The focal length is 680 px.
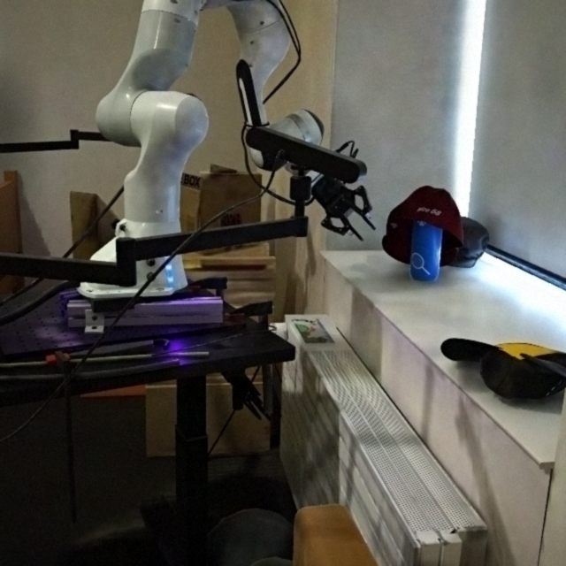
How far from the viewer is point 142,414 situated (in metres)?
2.675

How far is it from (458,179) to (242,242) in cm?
128.6

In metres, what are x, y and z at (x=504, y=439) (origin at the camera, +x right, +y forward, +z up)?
(0.299, 0.918, -0.212)

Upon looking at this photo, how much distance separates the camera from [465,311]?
1407 mm

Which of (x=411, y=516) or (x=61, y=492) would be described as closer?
(x=411, y=516)

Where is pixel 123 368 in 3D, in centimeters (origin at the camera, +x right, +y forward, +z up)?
(-26.9, 114.6, -14.4)

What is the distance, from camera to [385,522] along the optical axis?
102.6 cm

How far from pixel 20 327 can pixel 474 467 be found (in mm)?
858

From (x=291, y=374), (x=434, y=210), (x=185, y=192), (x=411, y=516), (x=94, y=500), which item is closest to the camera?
(x=411, y=516)

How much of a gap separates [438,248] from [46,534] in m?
1.333

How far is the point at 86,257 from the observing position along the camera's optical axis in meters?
2.814

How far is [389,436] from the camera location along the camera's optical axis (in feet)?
3.994

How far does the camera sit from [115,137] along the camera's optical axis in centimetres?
134.3

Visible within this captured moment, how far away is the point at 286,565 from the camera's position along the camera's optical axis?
5.066 ft

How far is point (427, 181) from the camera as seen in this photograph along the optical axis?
6.508 ft

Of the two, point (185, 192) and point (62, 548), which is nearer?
point (62, 548)

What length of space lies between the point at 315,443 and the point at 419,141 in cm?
93.3

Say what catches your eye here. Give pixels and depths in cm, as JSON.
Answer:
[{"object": "maroon cap", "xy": [427, 200], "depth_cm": 158.0}, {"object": "blue cylindrical container", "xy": [428, 236], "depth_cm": 161.5}]
